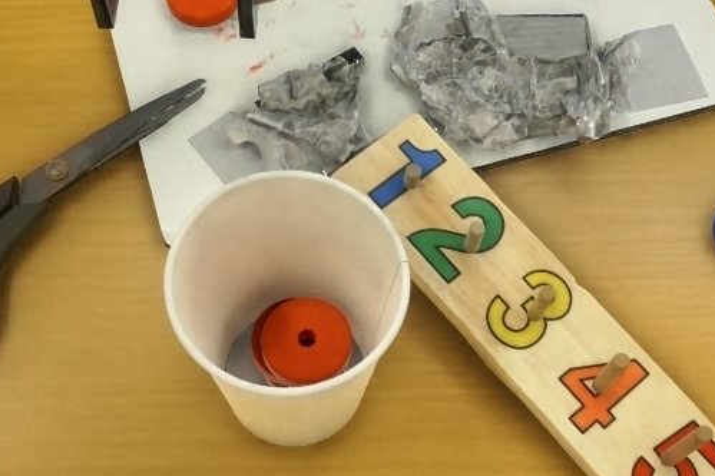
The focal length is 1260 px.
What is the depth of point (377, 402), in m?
0.549
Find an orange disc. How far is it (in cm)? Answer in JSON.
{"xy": [331, 321], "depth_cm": 52.4}
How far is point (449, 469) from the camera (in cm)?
53.6
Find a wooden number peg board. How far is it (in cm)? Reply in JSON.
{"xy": [502, 291], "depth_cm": 55.3}
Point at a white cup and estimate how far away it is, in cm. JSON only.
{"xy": [218, 296], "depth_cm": 51.4}
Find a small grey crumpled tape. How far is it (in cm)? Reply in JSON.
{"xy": [320, 134], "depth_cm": 58.8}
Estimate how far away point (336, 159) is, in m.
0.584
